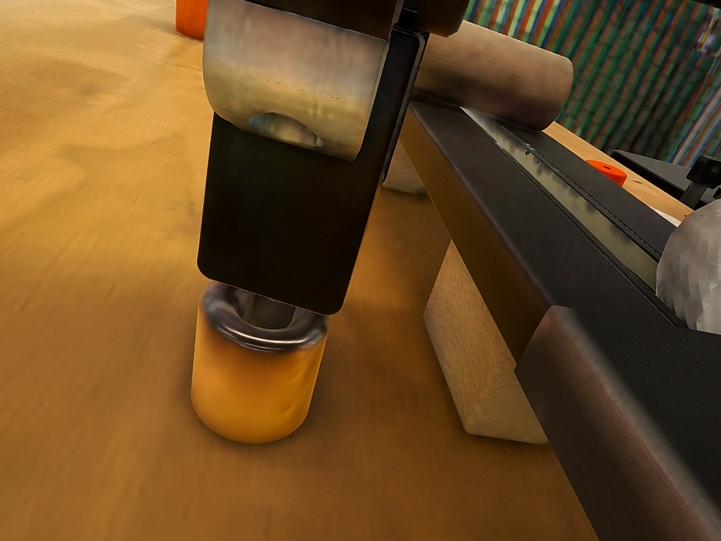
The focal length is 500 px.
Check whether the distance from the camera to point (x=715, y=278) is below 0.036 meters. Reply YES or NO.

NO

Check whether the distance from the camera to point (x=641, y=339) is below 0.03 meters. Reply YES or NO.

NO

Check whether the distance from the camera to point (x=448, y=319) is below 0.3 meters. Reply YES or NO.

YES

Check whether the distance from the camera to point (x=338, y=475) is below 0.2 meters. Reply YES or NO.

YES

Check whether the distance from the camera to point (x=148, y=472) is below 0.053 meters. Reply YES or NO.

NO

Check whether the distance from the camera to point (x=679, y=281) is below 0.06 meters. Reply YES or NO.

NO

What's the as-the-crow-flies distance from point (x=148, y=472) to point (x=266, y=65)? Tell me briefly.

Point (x=266, y=65) lies at a distance from point (x=148, y=472) of about 0.082 meters.

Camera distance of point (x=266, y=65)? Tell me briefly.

In this image, the depth of point (x=266, y=65) is roughly 0.043 meters.

